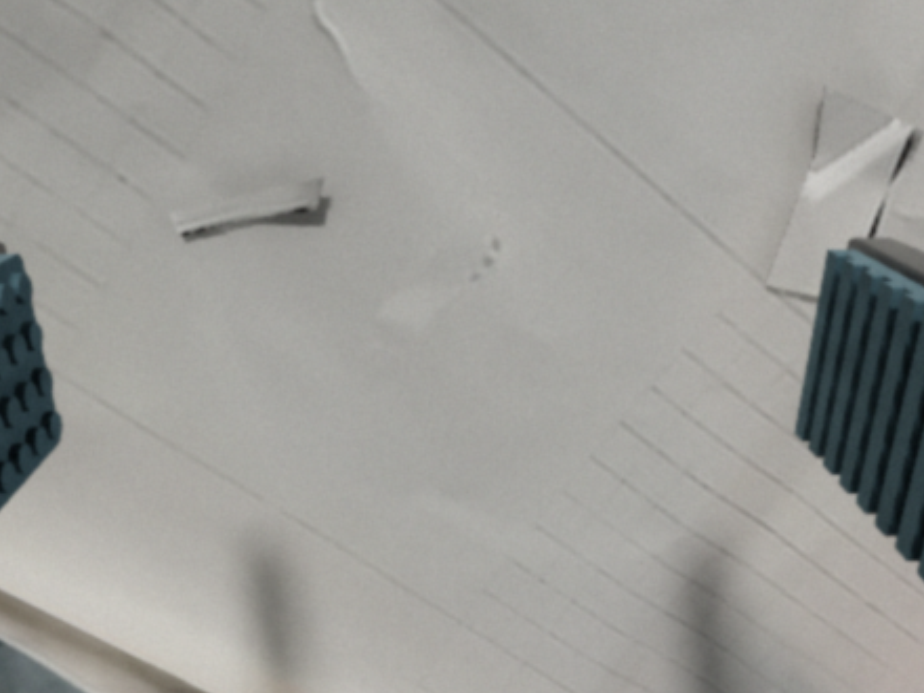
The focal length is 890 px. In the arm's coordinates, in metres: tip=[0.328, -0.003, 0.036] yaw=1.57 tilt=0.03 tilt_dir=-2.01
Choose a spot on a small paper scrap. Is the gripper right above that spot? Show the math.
Small paper scrap: pixel (874, 164)
Going straight down, the gripper lands at: (443, 217)
Offset right in the image ≈ 0.081 m
Offset up in the image ≈ 0.010 m
Image right, in the arm's axes = (cos(yaw), sin(yaw)) = (cos(1.57), sin(1.57)) = (0.001, 1.000)
Image up, in the arm's axes = (-sin(yaw), cos(yaw)) = (-1.000, 0.001)
Move = offset right × image right + offset up × image up = 0.081 × (0.001, 1.000) + 0.010 × (-1.000, 0.001) = (-0.010, 0.081) m
Goal = tip + move = (0.328, -0.003) + (-0.010, 0.081) = (0.318, 0.078) m
Distance to move = √((-0.010)² + 0.081²) = 0.082 m
Lined up (within 0.02 m)? 0.082 ≥ 0.02, so no
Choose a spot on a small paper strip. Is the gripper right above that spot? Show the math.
Small paper strip: pixel (259, 202)
Going straight down, the gripper lands at: (443, 217)
Offset right in the image ≈ -0.034 m
Offset up in the image ≈ 0.003 m
Image right, in the arm's axes = (cos(yaw), sin(yaw)) = (cos(1.57), sin(1.57)) = (0.001, 1.000)
Image up, in the arm's axes = (-sin(yaw), cos(yaw)) = (-1.000, 0.001)
Move = offset right × image right + offset up × image up = -0.034 × (0.001, 1.000) + 0.003 × (-1.000, 0.001) = (-0.003, -0.034) m
Goal = tip + move = (0.328, -0.003) + (-0.003, -0.034) = (0.325, -0.037) m
Distance to move = √((-0.003)² + (-0.034)²) = 0.034 m
Lined up (within 0.02 m)? 0.034 ≥ 0.02, so no
